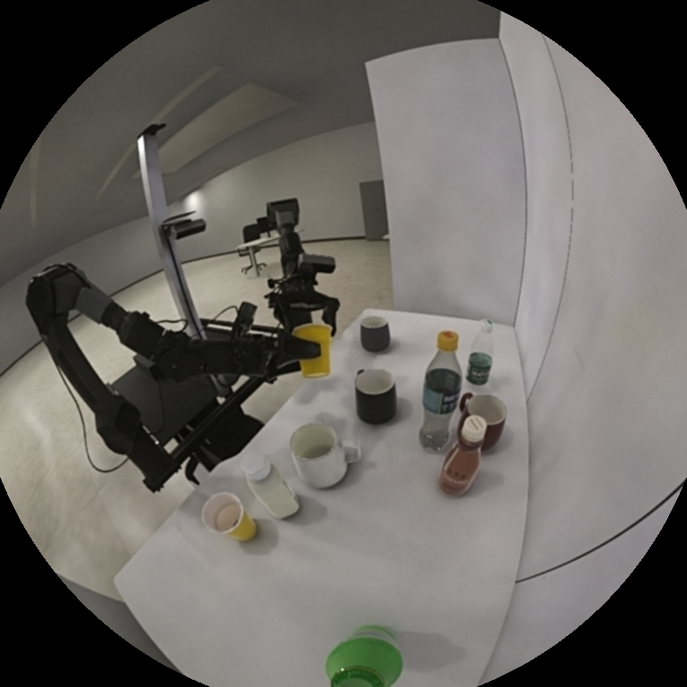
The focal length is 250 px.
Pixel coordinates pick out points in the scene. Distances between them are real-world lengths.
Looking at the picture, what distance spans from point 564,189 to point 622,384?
1.196ft

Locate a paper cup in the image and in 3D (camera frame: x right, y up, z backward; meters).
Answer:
[225,506], at (-0.195, -0.270, -0.328)

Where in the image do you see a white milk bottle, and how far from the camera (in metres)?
[257,462], 0.302 metres

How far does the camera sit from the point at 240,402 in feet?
2.193

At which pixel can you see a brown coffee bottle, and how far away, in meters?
(466, 464), 0.302 meters

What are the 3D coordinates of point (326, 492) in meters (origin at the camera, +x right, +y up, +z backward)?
(-0.031, -0.264, -0.396)

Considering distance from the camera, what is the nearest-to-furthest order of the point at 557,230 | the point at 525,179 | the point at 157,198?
the point at 557,230 → the point at 157,198 → the point at 525,179

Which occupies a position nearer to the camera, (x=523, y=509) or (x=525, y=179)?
(x=523, y=509)

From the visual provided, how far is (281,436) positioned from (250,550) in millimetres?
262

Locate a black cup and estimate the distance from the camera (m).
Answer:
(370, 388), 0.576 m

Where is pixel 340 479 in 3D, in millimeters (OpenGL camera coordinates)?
(-6, -242, -410)

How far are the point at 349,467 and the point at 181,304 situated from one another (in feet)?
1.689

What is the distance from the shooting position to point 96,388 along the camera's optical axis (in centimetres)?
28.3

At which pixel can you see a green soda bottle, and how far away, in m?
[379,628], 0.164 m

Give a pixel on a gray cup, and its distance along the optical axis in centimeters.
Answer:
[369,329], 71.8 centimeters

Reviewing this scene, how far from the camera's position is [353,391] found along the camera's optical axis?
0.625 meters

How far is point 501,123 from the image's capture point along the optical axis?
457 millimetres

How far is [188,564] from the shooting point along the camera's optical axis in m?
0.258

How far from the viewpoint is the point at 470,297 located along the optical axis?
2.761ft

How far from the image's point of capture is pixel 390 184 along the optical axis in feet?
2.633

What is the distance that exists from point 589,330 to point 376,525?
430 mm

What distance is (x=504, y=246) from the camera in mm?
675

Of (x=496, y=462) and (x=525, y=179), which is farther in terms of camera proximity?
(x=525, y=179)
